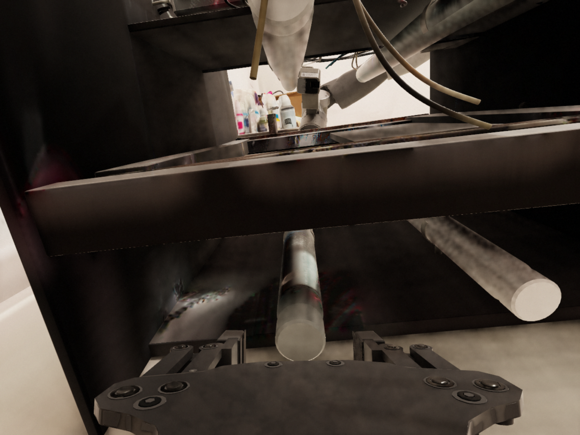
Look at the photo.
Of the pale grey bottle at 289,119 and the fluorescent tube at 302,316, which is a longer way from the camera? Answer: That would be the pale grey bottle.
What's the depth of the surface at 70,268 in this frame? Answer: Roughly 5.6 inches from the viewpoint.
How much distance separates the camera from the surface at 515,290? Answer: Depth: 6.2 inches.
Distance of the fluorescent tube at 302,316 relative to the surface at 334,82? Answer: Roughly 26.0 inches in a straight line.
